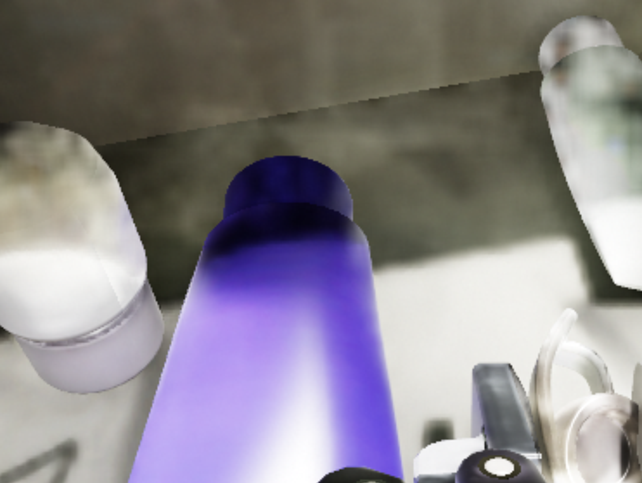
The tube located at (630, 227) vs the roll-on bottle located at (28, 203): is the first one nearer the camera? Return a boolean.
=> false
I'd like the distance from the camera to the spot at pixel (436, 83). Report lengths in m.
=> approx. 0.311 meters
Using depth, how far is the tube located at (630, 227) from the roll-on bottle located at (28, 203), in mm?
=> approx. 149 millimeters
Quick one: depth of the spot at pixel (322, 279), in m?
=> approx. 0.205 meters
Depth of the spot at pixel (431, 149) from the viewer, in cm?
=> approx. 28.9 centimeters
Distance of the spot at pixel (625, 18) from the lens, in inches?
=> approx. 11.8 inches
